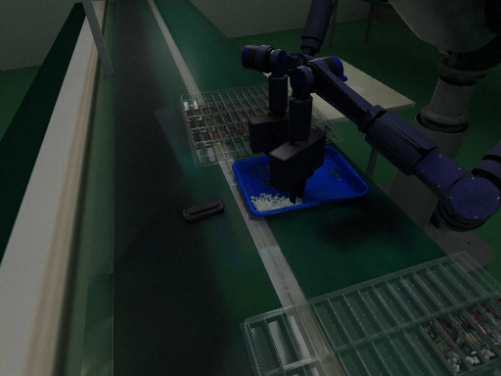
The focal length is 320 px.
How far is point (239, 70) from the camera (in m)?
1.644
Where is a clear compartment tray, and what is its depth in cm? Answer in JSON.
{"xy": [199, 149], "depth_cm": 107.0}
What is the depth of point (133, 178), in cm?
96.9
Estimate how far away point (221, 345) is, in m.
0.579
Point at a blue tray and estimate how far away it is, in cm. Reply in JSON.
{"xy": [340, 190], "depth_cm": 88.8}
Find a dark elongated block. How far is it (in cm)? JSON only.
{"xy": [213, 207], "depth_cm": 82.8}
